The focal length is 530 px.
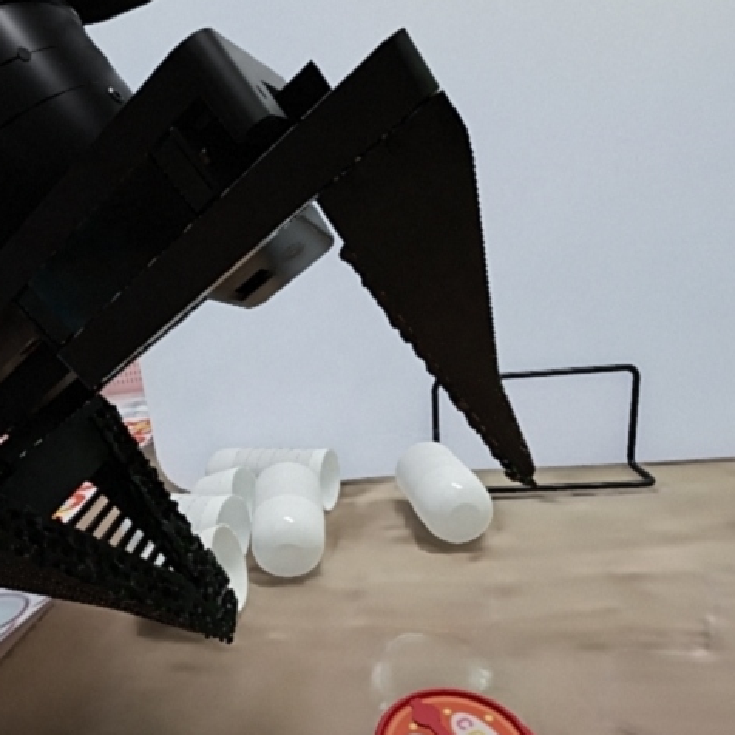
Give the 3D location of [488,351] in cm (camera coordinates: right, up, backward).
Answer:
(2.0, 0.2, -9.5)

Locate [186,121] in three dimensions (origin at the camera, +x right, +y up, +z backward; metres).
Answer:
(-0.026, 0.034, -0.078)

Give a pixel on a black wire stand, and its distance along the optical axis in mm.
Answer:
[522,374], 430 mm

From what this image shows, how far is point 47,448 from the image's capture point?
0.131 m

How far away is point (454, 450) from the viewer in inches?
17.71

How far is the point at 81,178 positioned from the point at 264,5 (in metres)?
0.385

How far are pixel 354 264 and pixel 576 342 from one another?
390 mm

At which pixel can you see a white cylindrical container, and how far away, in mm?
(470, 513), 315 mm

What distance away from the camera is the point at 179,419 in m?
0.422

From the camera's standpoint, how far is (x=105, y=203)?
3.03 inches

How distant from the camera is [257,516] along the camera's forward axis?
0.301m

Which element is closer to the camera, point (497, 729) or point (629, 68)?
point (497, 729)

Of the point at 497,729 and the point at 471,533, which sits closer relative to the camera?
the point at 497,729

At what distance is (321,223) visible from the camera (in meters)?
0.187

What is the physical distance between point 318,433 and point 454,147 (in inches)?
14.84

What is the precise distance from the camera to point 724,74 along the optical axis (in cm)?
41.3

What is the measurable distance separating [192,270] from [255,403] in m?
0.357

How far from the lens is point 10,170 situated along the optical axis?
0.083 meters
